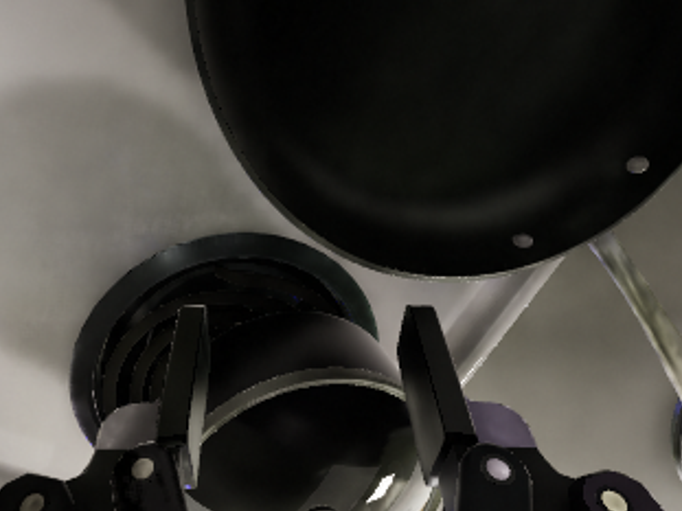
Input: Depth reading at the small black pot located at (253,358)?
Output: 10.3 inches.
Input: Measure the spot at (55,288) to the spot at (604,259), straight line.
Output: 11.5 inches.
Input: How far is the spot at (55,288) from where the picture was taken?
Output: 10.7 inches.
Input: Which has the lower depth value, the spot at (283,373) or the spot at (604,259)?
Output: The spot at (283,373).
Input: Let me know the depth of the spot at (498,141).
Output: 11.8 inches.
Input: camera to the spot at (680,95) distance pls
Output: 11.6 inches.
Input: In terms of distance to the camera, which is greater: the spot at (288,343) or the spot at (387,341)?
Output: The spot at (387,341).
